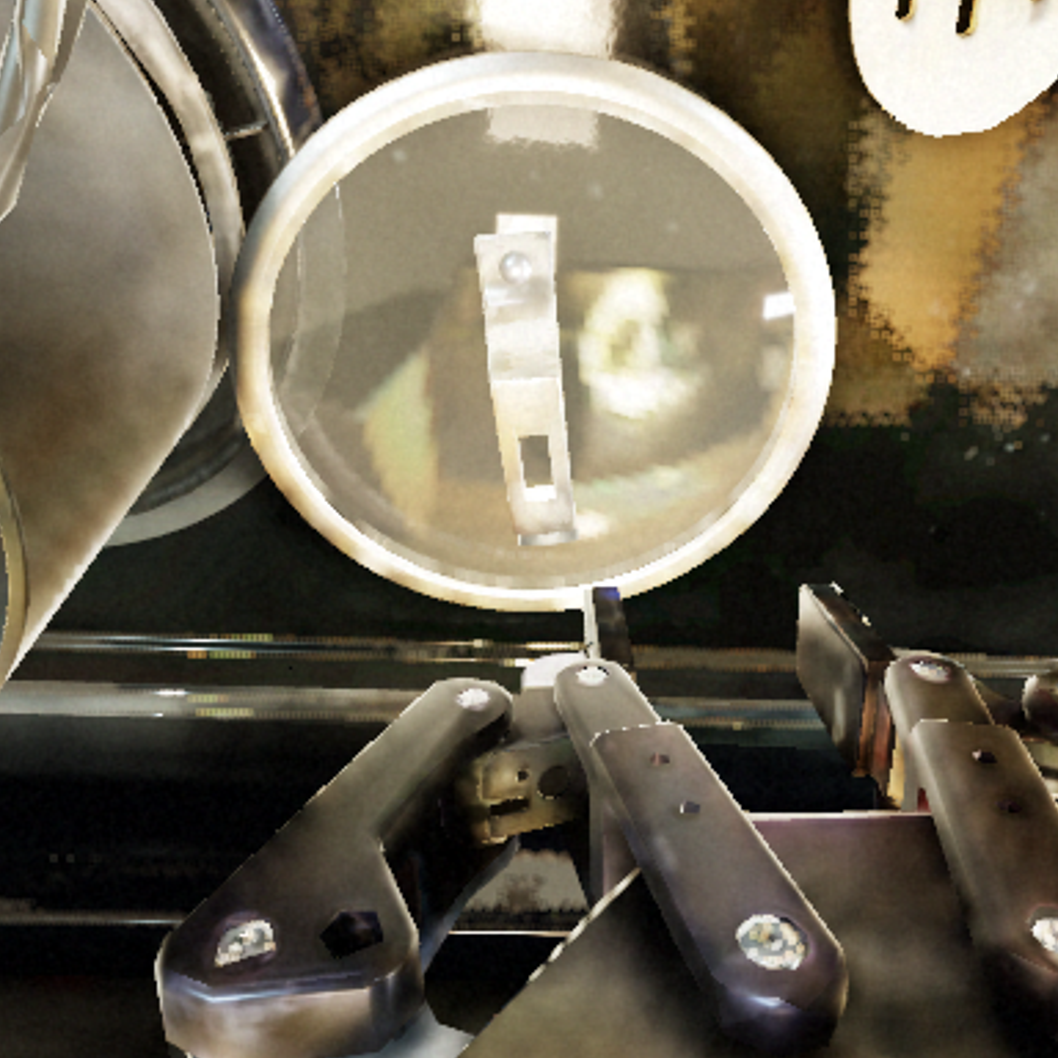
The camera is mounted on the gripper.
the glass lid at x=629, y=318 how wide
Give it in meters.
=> Around 0.171 m, I'd say.
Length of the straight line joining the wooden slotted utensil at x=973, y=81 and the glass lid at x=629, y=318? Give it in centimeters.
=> They're about 9.8 cm apart.
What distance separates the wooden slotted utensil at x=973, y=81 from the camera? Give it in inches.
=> 7.5 in.
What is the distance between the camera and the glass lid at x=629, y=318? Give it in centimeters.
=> 21.4 cm.
